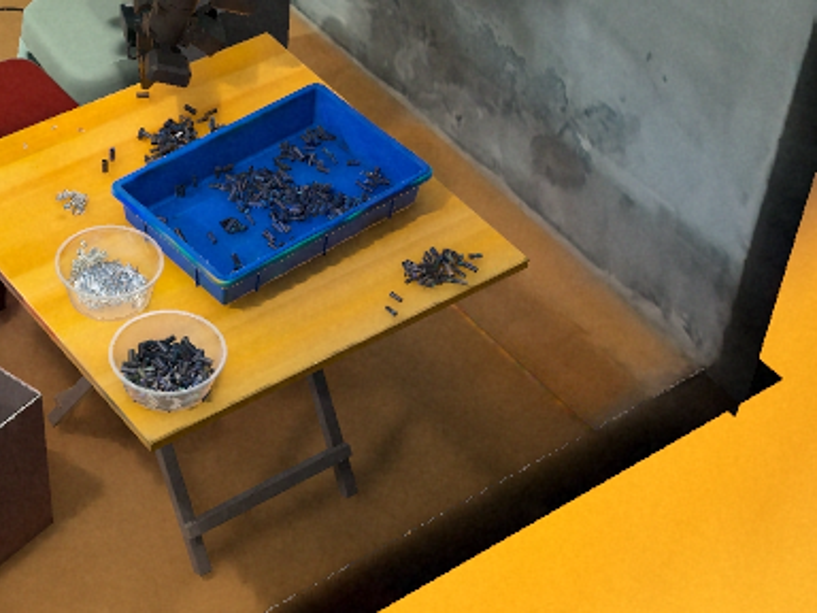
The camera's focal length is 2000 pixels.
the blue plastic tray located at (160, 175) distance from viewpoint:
270 cm
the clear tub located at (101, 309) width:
14 cm
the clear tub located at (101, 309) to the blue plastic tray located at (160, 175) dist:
26 cm
